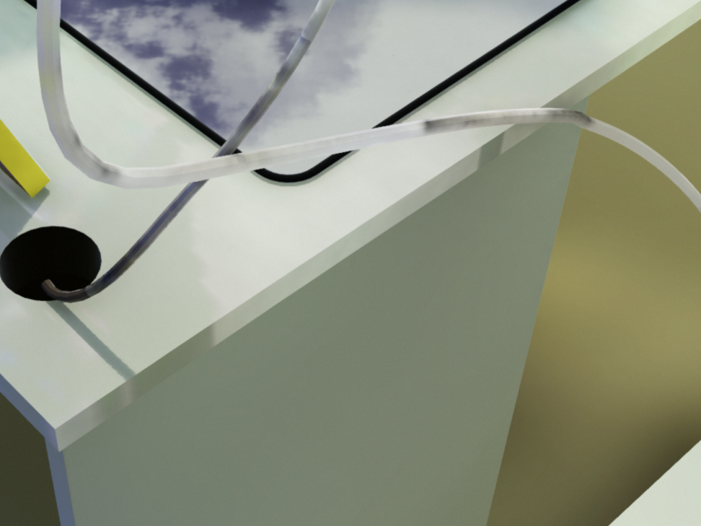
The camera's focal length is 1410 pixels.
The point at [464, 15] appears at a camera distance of 92.7 cm.
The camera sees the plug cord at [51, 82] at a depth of 52.2 cm.
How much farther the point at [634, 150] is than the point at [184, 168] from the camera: 37.1 cm.
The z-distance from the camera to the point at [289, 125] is 84.7 cm.
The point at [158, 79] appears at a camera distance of 86.8 cm.
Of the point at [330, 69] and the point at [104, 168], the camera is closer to the point at [104, 168].
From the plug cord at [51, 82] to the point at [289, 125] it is 33.3 cm.
